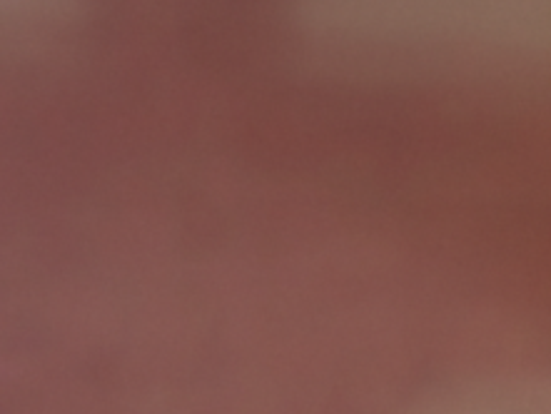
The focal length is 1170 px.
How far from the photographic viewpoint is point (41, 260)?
69 mm

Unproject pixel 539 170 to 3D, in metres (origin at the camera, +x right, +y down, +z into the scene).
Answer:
(0.016, -0.002, 0.069)

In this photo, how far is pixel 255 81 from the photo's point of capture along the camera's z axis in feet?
0.220

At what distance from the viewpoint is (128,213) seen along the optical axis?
69 millimetres

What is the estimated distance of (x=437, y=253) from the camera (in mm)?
70

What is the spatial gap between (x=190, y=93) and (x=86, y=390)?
0.063ft

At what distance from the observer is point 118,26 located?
66mm

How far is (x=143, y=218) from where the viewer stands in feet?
0.225

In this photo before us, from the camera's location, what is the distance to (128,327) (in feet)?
0.230

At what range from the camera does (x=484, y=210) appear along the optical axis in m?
0.070

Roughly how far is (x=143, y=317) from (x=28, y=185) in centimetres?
1.0

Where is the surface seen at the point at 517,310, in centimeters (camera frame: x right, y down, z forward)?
(1.5, 0.6, 7.1)

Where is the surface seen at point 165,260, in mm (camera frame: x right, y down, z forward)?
(-6, 3, 69)

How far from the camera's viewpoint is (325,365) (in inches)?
2.81
